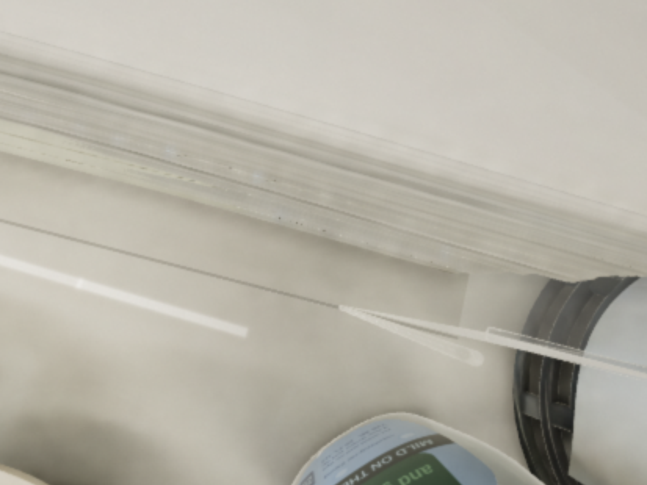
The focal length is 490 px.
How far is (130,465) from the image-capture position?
0.210 m

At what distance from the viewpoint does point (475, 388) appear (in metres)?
0.231

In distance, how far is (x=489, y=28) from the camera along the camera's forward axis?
6.4 cm

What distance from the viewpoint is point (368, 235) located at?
0.180 metres

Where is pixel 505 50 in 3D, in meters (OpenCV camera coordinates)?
(0.022, -0.025, 0.064)

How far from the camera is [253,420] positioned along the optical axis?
21.8 cm

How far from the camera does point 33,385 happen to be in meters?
0.208

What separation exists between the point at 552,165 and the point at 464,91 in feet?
0.049

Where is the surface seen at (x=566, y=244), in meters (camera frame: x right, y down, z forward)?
(0.044, 0.000, 0.096)

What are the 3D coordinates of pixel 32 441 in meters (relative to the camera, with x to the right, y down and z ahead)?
(-0.127, 0.084, 0.206)

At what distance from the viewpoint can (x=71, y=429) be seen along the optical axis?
208 mm

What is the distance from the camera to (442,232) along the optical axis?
4.83 inches

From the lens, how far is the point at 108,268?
21.5 cm
